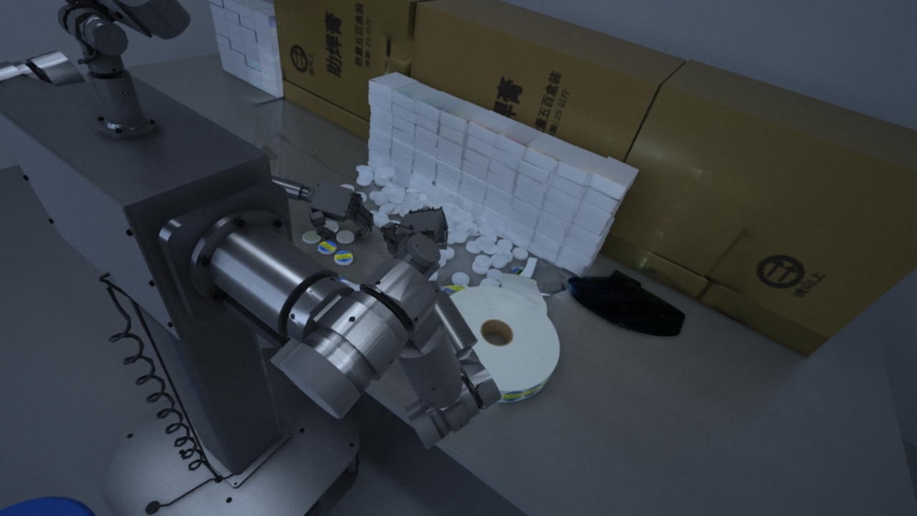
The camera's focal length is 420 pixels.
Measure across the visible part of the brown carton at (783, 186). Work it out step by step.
Physical size ≈ 59.7 cm
Opposite edges: (733, 292), (824, 101)
Size in pixels = √((824 - 733)² + (292 - 101)²) = 212 px
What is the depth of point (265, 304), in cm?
45.9
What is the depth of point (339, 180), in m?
1.511
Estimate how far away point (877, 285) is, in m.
1.056
